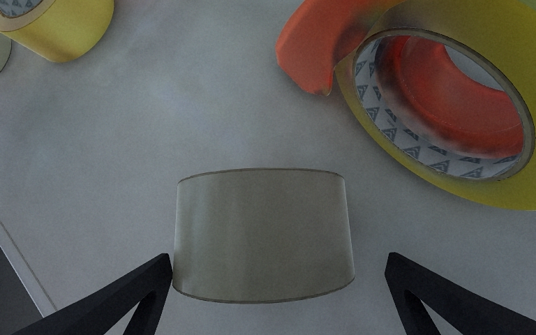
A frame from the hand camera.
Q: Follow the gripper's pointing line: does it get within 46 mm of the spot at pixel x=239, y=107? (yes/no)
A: No.
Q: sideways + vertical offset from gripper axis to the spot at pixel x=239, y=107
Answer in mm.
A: 30 mm left, then 57 mm up.
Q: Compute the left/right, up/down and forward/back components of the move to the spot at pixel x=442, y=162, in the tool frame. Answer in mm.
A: 89 mm right, then 37 mm up, then 34 mm forward.
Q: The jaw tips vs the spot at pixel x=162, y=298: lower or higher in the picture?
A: Higher.
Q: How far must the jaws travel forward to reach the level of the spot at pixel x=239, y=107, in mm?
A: Approx. 113 mm.
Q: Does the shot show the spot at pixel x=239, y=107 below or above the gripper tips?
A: Above.
